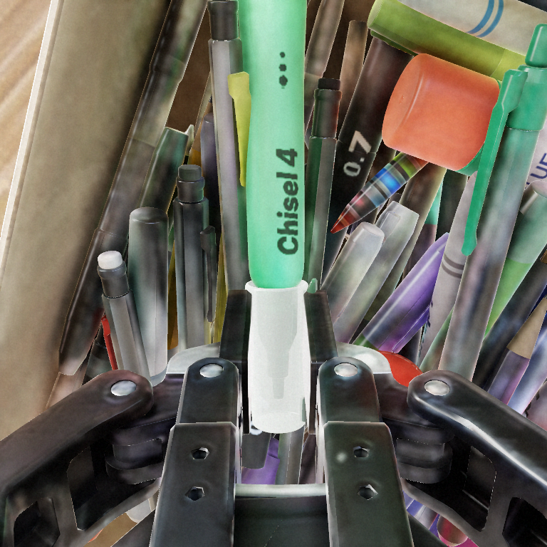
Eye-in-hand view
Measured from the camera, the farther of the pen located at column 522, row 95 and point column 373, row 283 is point column 373, row 283.
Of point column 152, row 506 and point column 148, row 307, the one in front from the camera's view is point column 148, row 307.
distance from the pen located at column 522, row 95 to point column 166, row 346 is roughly 121mm
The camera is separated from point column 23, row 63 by 227mm.
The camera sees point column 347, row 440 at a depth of 107mm.
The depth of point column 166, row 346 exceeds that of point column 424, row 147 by 29mm.
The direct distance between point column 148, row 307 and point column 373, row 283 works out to 69mm.
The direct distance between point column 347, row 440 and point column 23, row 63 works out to 192mm.
